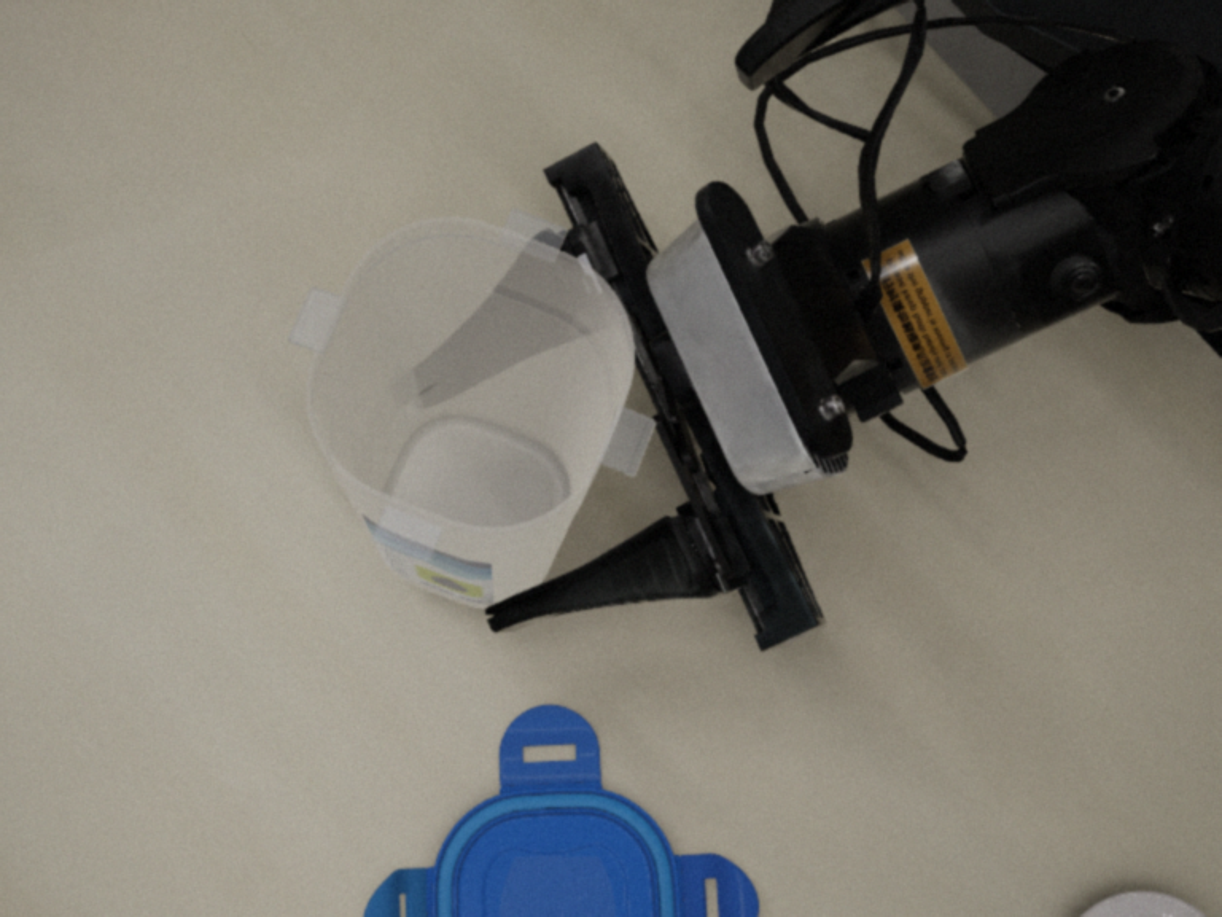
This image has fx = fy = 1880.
Q1. The clear container @ (482, 459) — how wide is it in reality, in inches? Roughly is fine. Number only.
A1. 3

Q2. What is the distance between the camera and the clear container @ (482, 459), in inches? Roughly is fine. Number only.
A2. 24

